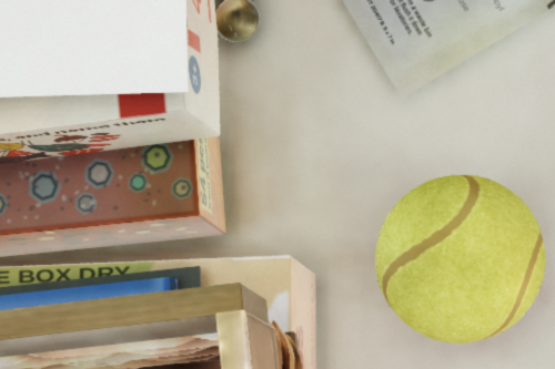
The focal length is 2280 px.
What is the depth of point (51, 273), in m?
0.87
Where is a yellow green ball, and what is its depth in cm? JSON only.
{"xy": [462, 278], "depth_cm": 82.5}
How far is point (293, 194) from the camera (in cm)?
91.9
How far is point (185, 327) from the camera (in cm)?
75.4
